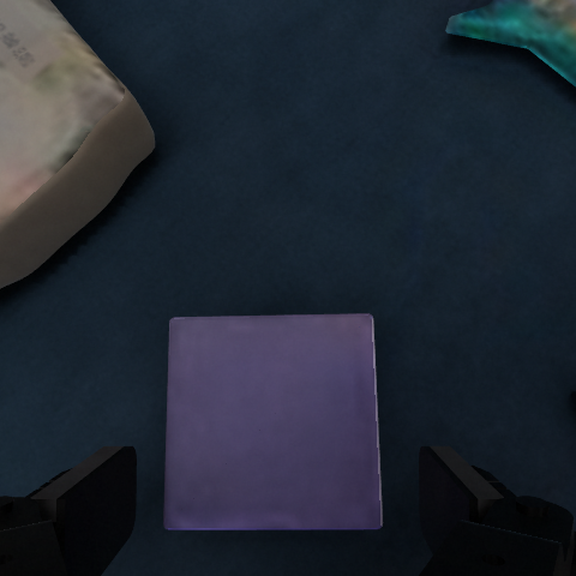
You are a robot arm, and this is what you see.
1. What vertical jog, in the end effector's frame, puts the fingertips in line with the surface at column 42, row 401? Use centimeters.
It's 1.3 cm up.
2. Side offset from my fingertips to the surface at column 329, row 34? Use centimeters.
Roughly 1.7 cm to the right.
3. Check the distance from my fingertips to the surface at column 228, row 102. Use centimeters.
Looks like 14.4 cm.
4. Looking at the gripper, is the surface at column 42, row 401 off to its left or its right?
Left, judging by the image.
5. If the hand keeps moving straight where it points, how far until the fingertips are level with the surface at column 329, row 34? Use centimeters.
About 7.2 cm.
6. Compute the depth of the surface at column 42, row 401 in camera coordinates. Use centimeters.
16.9 cm from the camera.
